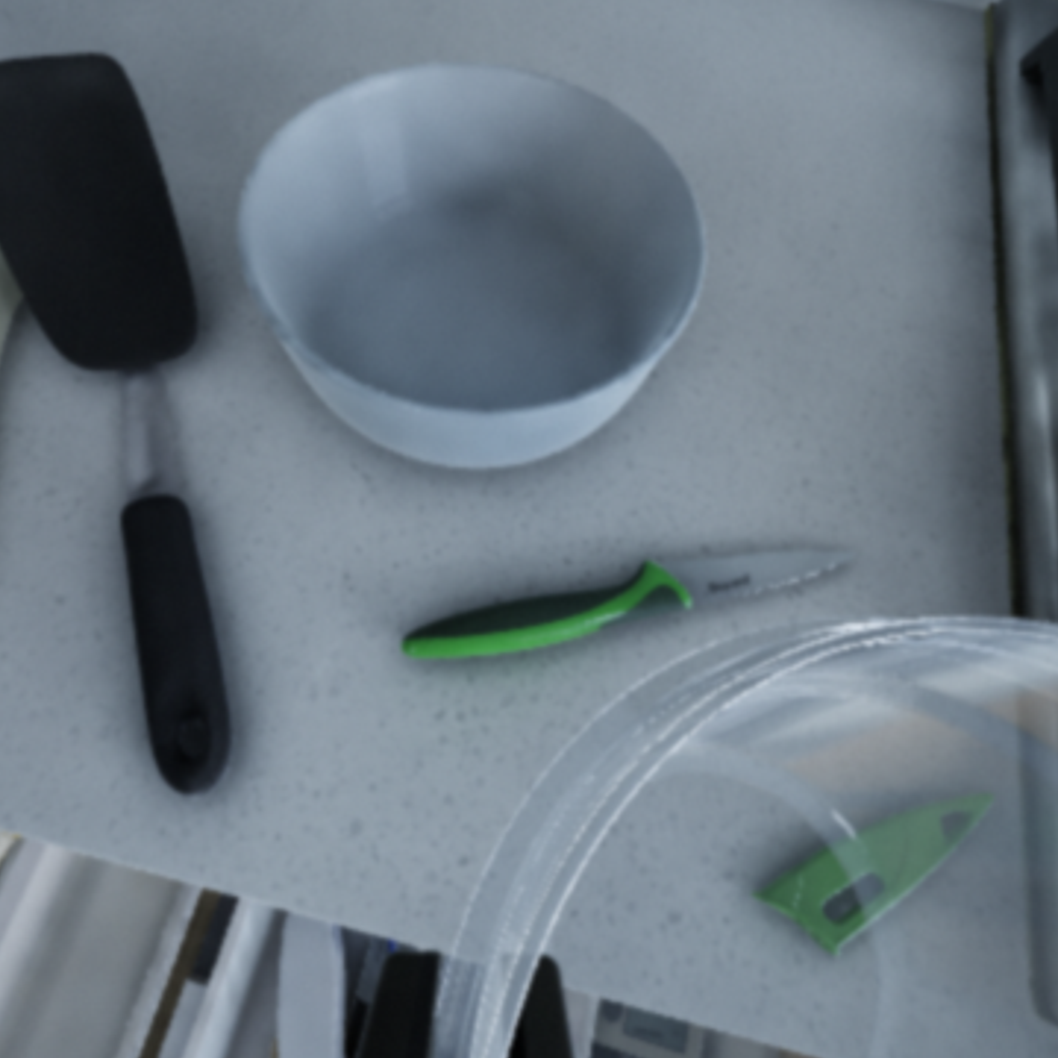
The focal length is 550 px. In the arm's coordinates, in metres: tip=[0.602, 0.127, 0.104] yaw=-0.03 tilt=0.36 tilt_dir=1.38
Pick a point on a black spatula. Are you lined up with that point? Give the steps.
Black spatula: pixel (92, 254)
Spot straight below the gripper: (460, 839)
Gap right in the picture ≈ -0.162 m
Gap up in the picture ≈ 0.235 m
Picture right, in the arm's axes = (cos(yaw), sin(yaw)) = (cos(-0.03), sin(-0.03)) = (1.000, -0.030)
Picture up, in the arm's axes = (-sin(yaw), cos(yaw)) = (0.030, 1.000)
Move = gap right × picture right + gap up × picture up = -0.162 × (1.000, -0.030) + 0.235 × (0.030, 1.000) = (-0.155, 0.240) m
Target = tip + move = (0.602, 0.127) + (-0.155, 0.240) = (0.447, 0.367) m
Length of the move = √((-0.155)² + 0.240²) = 0.286 m
Lined up (within 0.02 m)? 0.286 ≥ 0.02, so no
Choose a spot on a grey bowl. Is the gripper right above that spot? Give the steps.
Grey bowl: pixel (468, 260)
Spot straight below the gripper: (460, 839)
Gap right in the picture ≈ 0.000 m
Gap up in the picture ≈ 0.268 m
Picture right, in the arm's axes = (cos(yaw), sin(yaw)) = (cos(-0.03), sin(-0.03)) = (1.000, -0.030)
Picture up, in the arm's axes = (-sin(yaw), cos(yaw)) = (0.030, 1.000)
Move = gap right × picture right + gap up × picture up = 0.000 × (1.000, -0.030) + 0.268 × (0.030, 1.000) = (0.008, 0.268) m
Target = tip + move = (0.602, 0.127) + (0.008, 0.268) = (0.610, 0.395) m
Length of the move = √(0.008² + 0.268²) = 0.268 m
Lined up (within 0.02 m)? 0.268 ≥ 0.02, so no
